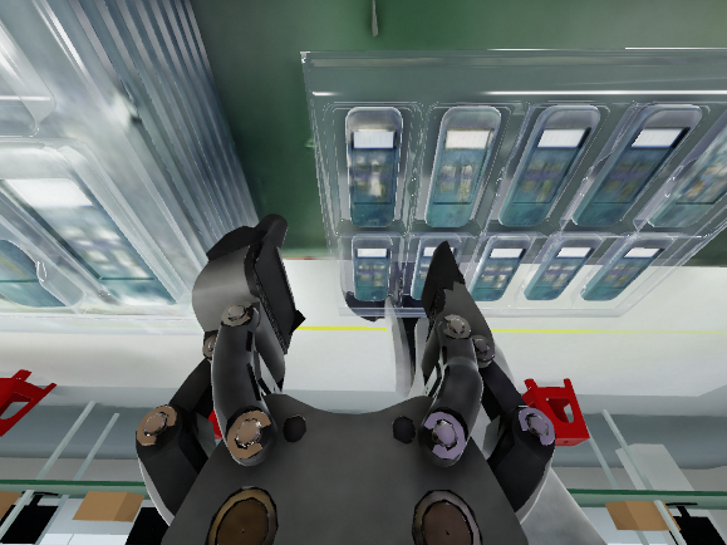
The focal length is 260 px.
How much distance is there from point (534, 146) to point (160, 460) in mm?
331

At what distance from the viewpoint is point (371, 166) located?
10.61 inches

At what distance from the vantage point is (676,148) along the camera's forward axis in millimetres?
251

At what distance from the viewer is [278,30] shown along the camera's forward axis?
8.10 inches

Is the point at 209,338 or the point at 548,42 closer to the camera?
the point at 209,338

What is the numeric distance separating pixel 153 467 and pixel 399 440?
0.058m

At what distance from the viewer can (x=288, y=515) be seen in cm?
5.2

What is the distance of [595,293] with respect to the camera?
0.404m

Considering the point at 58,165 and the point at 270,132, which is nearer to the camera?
the point at 58,165

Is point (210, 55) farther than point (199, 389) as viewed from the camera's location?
Yes

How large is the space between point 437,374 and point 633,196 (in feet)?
1.223

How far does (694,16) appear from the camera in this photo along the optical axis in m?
0.197

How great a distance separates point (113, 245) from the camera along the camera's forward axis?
0.176 meters

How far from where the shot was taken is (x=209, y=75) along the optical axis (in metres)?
0.225

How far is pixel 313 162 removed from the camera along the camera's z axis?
281 mm

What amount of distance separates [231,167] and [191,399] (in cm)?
25.2

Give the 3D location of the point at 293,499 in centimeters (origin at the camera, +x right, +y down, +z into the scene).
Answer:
(-1.4, 4.6, 5.4)

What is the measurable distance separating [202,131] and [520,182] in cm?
30.6

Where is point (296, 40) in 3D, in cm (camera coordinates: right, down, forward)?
(-5.4, -18.9, 21.0)

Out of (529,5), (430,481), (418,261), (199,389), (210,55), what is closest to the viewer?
(430,481)

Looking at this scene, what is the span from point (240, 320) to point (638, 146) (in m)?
0.378

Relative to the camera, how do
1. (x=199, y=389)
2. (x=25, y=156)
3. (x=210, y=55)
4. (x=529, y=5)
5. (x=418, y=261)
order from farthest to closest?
(x=418, y=261), (x=210, y=55), (x=529, y=5), (x=25, y=156), (x=199, y=389)

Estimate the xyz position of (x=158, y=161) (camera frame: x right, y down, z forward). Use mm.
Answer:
(-127, -70, 162)
